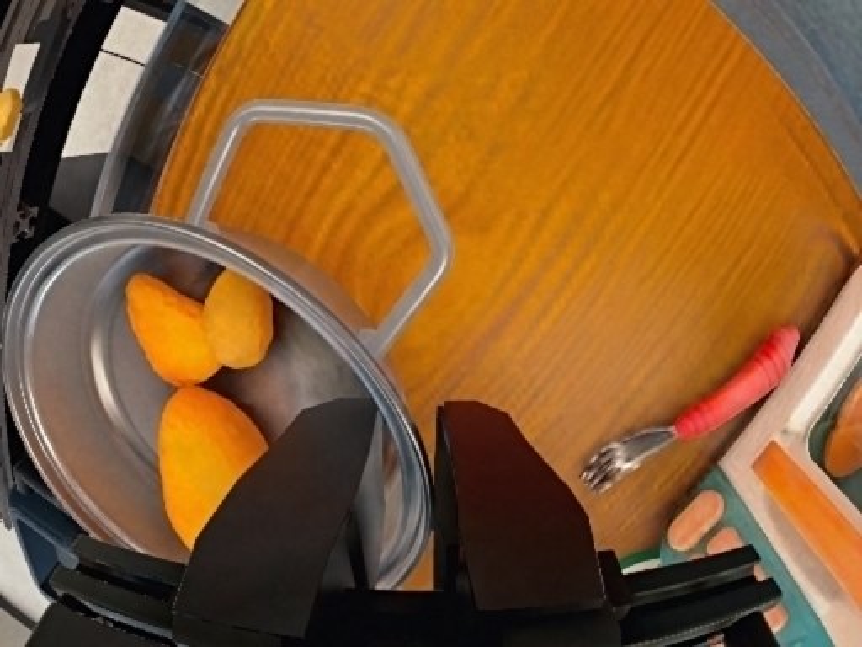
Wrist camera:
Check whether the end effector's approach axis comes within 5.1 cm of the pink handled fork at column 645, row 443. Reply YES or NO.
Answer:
NO
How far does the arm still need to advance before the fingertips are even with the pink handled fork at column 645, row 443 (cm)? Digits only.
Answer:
8.3
